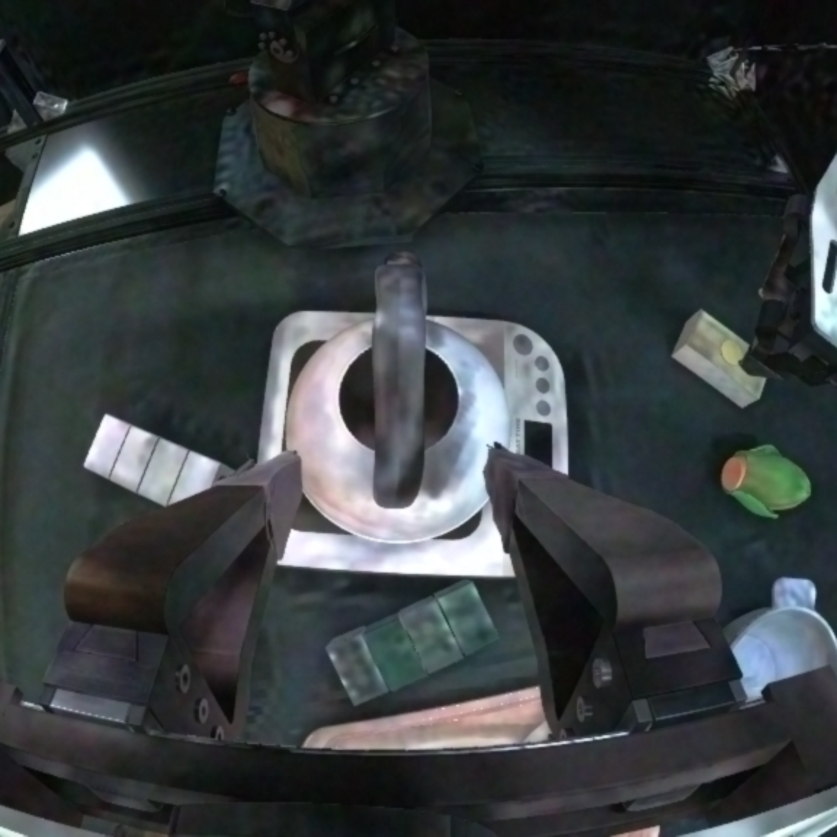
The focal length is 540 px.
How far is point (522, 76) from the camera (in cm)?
43.2
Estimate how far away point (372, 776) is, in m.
0.058
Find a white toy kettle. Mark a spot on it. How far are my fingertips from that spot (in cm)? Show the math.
Where the fingertips would meet: pixel (392, 478), depth ≈ 14.3 cm
White toy kettle: pixel (410, 462), depth ≈ 19.1 cm
Ahead = object depth - fingertip depth = 19.1 - 14.3 = 4.8 cm
Right of the fingertips ≈ 0.6 cm
Down from the fingertips ≈ 0.0 cm
Total distance = √(ahead² + right² + down²) = √(4.8² + 0.6² + 0.0²) = 4.8 cm
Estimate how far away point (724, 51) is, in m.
0.412
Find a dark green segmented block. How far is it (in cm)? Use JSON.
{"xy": [441, 640], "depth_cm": 27.1}
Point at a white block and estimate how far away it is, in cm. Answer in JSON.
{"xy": [169, 472], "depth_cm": 29.4}
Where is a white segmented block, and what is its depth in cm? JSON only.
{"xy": [108, 435], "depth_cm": 29.9}
